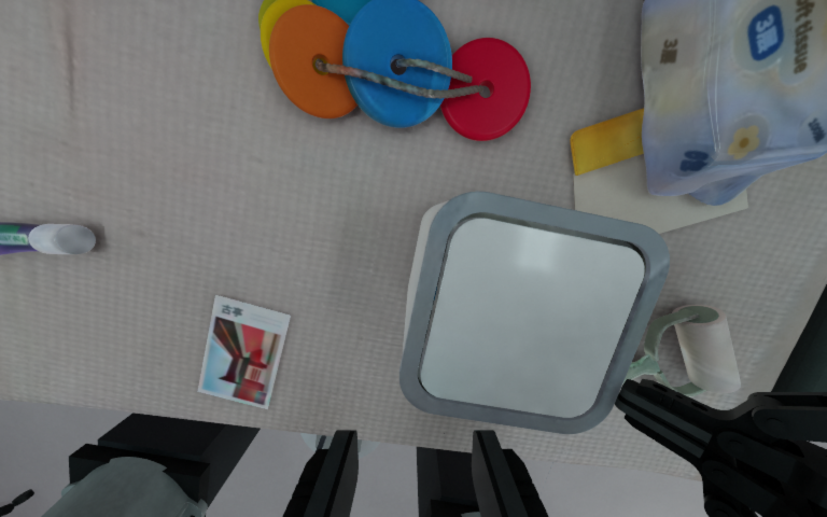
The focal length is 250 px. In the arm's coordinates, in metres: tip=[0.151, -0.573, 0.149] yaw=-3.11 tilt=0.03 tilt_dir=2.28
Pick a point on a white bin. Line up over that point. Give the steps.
White bin: at (503, 352)
Where the gripper would land: (412, 355)
Offset right in the picture ≈ 0.055 m
Offset up in the picture ≈ 0.000 m
Picture right, in the arm's axes = (cos(yaw), sin(yaw)) = (cos(-3.11), sin(-3.11)) = (-1.000, -0.032)
Picture up, in the arm's axes = (-sin(yaw), cos(yaw)) = (0.032, -1.000)
Move = offset right · picture right + offset up · picture up = 0.055 · (-1.000, -0.032) + 0.000 · (0.032, -1.000) = (-0.055, -0.002) m
New position = tip + move = (0.151, -0.573) + (-0.055, -0.002) = (0.096, -0.575) m
Distance to move = √((-0.055)² + (-0.002)²) = 0.055 m
Lined up before moving (within 0.02 m)? 0.055 ≥ 0.02, so no
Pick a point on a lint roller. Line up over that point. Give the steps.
Lint roller: at (712, 374)
Where the gripper would land: (412, 355)
Offset right in the picture ≈ 0.366 m
Offset up in the picture ≈ -0.114 m
Picture right, in the arm's axes = (cos(yaw), sin(yaw)) = (cos(-3.11), sin(-3.11)) = (-1.000, -0.032)
Picture up, in the arm's axes = (-sin(yaw), cos(yaw)) = (0.032, -1.000)
Move = offset right · picture right + offset up · picture up = 0.366 · (-1.000, -0.032) + (-0.114) · (0.032, -1.000) = (-0.370, 0.102) m
New position = tip + move = (0.151, -0.573) + (-0.370, 0.102) = (-0.219, -0.471) m
Distance to move = √((-0.370)² + 0.102²) = 0.384 m
Lined up before moving (within 0.02 m)? 0.384 ≥ 0.02, so no
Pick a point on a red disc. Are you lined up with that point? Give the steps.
Red disc: at (489, 114)
Where the gripper would land: (412, 355)
Offset right in the picture ≈ 0.084 m
Offset up in the picture ≈ 0.180 m
Picture right, in the arm's axes = (cos(yaw), sin(yaw)) = (cos(-3.11), sin(-3.11)) = (-1.000, -0.032)
Picture up, in the arm's axes = (-sin(yaw), cos(yaw)) = (0.032, -1.000)
Move = offset right · picture right + offset up · picture up = 0.084 · (-1.000, -0.032) + 0.180 · (0.032, -1.000) = (-0.078, -0.183) m
New position = tip + move = (0.151, -0.573) + (-0.078, -0.183) = (0.073, -0.756) m
Distance to move = √((-0.078)² + (-0.183)²) = 0.199 m
Lined up (within 0.02 m)? 0.199 ≥ 0.02, so no
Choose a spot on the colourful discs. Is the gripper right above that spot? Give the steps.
Colourful discs: at (396, 83)
Where the gripper would land: (412, 355)
Offset right in the picture ≈ -0.012 m
Offset up in the picture ≈ 0.198 m
Picture right, in the arm's axes = (cos(yaw), sin(yaw)) = (cos(-3.11), sin(-3.11)) = (-1.000, -0.032)
Picture up, in the arm's axes = (-sin(yaw), cos(yaw)) = (0.032, -1.000)
Move = offset right · picture right + offset up · picture up = -0.012 · (-1.000, -0.032) + 0.198 · (0.032, -1.000) = (0.018, -0.198) m
New position = tip + move = (0.151, -0.573) + (0.018, -0.198) = (0.169, -0.771) m
Distance to move = √(0.018² + (-0.198)²) = 0.199 m
Lined up (within 0.02 m)? 0.199 ≥ 0.02, so no
